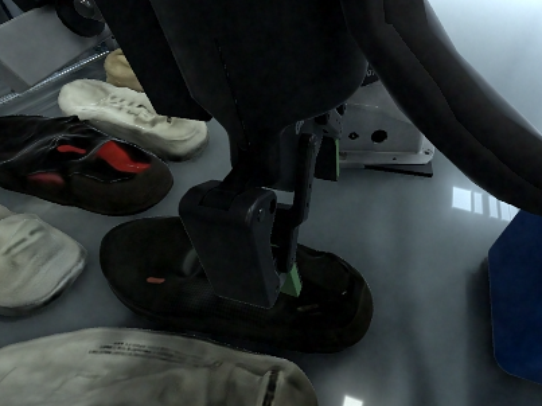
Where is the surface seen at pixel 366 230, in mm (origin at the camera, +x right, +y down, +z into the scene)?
(121, 33, 359)

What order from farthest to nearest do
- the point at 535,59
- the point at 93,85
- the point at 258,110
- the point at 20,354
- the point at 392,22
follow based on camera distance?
the point at 535,59, the point at 93,85, the point at 20,354, the point at 258,110, the point at 392,22

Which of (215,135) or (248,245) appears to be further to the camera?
(215,135)

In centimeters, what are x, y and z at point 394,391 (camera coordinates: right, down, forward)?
(10.7, 15.7, 24.6)

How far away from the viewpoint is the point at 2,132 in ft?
1.605

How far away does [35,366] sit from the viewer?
28.5 cm

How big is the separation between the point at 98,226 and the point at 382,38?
15.42 inches

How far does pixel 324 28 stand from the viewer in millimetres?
90

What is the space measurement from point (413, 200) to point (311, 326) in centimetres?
22.5

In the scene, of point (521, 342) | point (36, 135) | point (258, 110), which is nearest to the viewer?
point (258, 110)

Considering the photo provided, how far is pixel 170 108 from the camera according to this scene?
144 mm

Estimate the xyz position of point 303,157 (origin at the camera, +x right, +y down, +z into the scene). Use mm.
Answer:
(18, -20, 140)

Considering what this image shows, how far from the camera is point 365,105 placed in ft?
1.278

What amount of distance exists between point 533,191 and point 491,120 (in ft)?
0.076

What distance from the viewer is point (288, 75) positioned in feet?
0.321

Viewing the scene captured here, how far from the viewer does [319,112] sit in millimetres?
110

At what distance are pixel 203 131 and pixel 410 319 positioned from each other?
0.364 metres

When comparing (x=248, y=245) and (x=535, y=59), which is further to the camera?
(x=535, y=59)

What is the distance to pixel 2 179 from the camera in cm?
43.9

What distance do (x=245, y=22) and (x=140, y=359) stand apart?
0.263 metres

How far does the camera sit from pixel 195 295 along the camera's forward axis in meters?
0.291

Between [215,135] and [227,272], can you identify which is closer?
[227,272]
